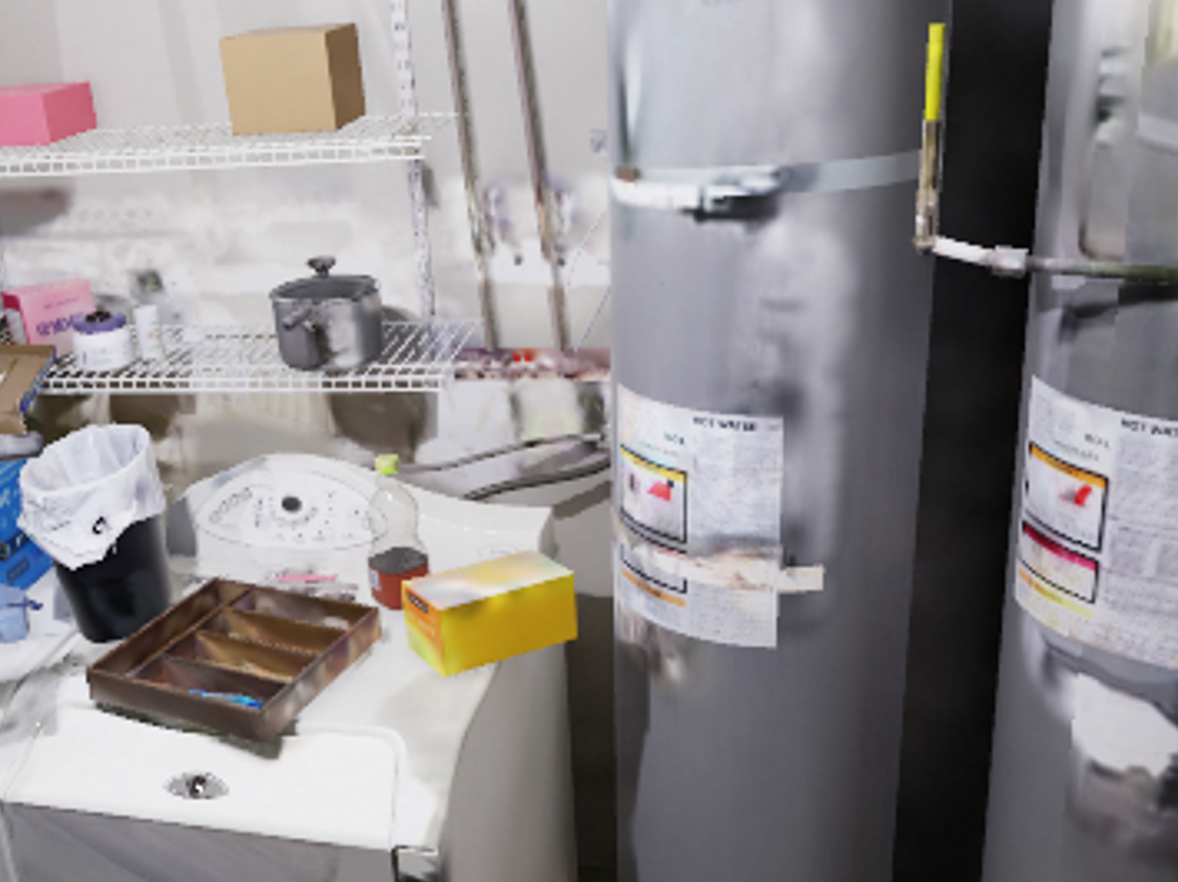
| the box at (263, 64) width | 0.2 m |
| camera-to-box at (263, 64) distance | 2.1 m |
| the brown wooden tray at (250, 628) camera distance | 2.0 m |
